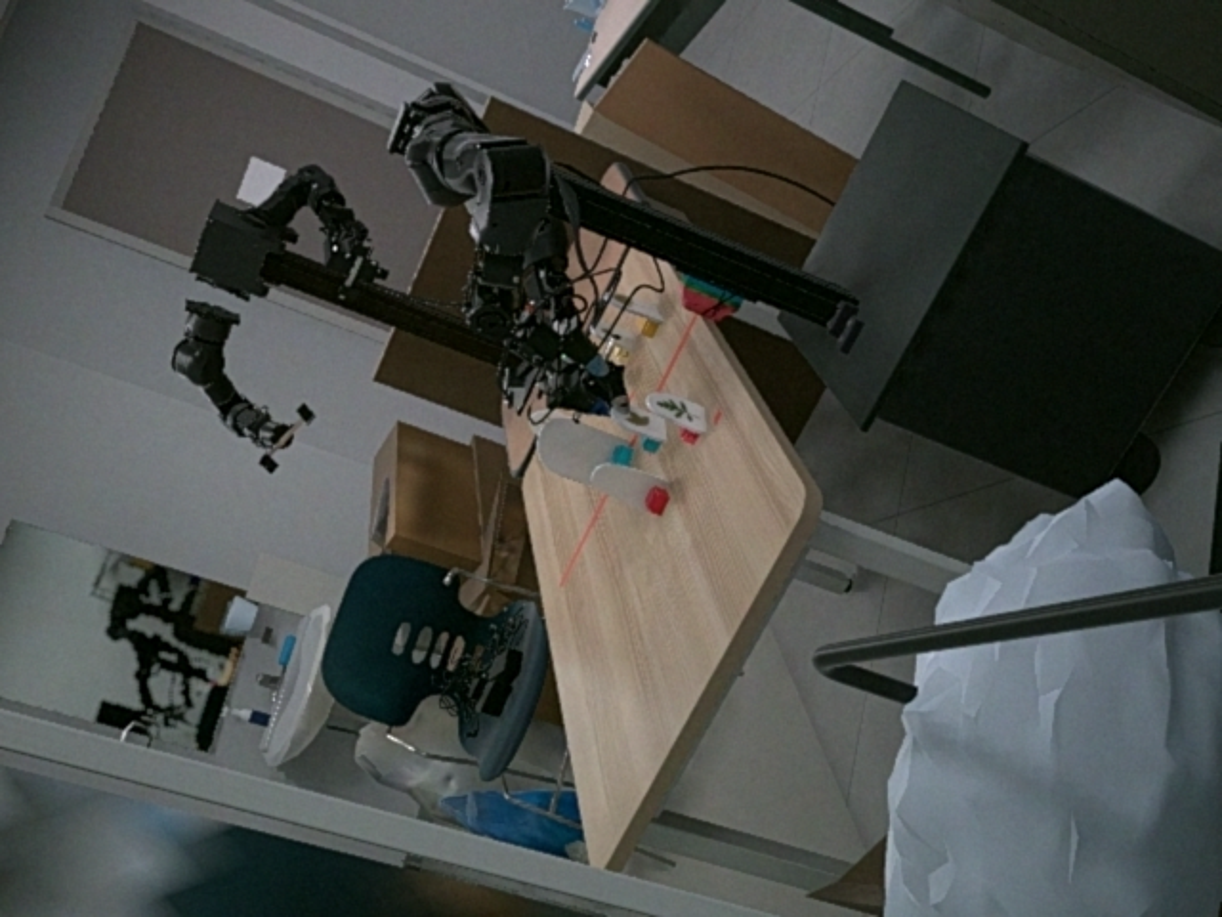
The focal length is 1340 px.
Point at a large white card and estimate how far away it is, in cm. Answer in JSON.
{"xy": [568, 461], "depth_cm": 218.7}
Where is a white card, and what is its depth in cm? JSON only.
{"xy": [644, 419], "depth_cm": 201.5}
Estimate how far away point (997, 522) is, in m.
2.505
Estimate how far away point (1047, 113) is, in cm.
284.1
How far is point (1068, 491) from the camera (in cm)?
210.1
